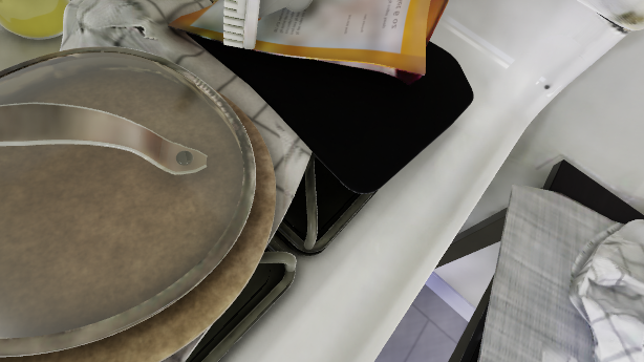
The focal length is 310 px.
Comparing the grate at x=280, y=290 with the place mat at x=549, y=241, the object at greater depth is the place mat.
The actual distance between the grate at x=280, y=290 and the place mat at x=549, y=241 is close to 42cm.
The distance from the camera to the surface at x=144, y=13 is 22cm.
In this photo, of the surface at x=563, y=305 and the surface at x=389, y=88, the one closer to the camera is the surface at x=389, y=88.
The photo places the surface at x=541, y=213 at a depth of 45cm.
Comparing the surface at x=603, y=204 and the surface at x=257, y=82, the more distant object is the surface at x=603, y=204.
